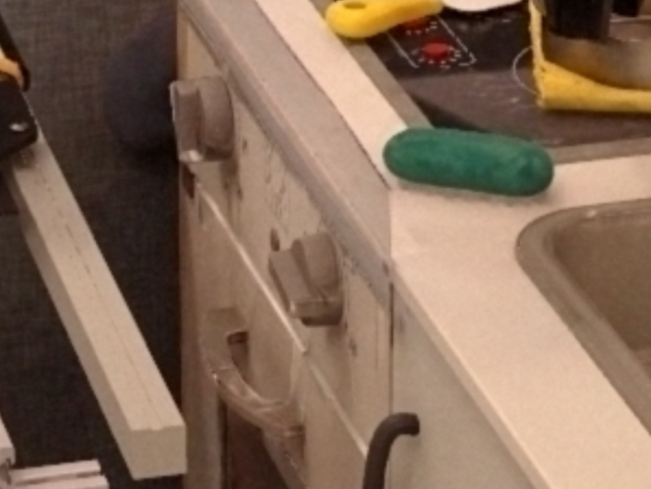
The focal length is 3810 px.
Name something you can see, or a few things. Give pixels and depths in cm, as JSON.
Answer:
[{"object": "toy knife", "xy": [389, 7], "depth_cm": 171.4}, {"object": "green rounded cylinder", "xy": [488, 156], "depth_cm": 155.2}, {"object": "oven knob", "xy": [212, 127], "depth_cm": 177.8}]

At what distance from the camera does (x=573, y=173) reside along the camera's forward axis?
1588 millimetres

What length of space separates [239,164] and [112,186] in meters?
0.231

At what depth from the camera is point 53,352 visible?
2.032 meters

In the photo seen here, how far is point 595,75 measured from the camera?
1.634 metres

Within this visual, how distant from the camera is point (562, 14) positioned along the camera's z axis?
159.8 centimetres

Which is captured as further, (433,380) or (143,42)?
(143,42)

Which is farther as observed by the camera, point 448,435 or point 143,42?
point 143,42

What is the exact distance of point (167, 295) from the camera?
203.7 centimetres

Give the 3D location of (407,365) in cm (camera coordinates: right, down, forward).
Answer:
(3.3, 4.9, 153.7)

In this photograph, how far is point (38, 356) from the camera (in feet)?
6.661

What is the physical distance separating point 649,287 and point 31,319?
54.7 centimetres

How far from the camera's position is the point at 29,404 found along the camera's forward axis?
6.695ft

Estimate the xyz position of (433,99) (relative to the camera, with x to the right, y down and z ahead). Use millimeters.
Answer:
(47, -63, 1648)

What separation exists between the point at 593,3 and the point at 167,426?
31.4cm

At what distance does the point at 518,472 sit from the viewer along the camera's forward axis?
4.611 feet

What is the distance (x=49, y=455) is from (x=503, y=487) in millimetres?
666
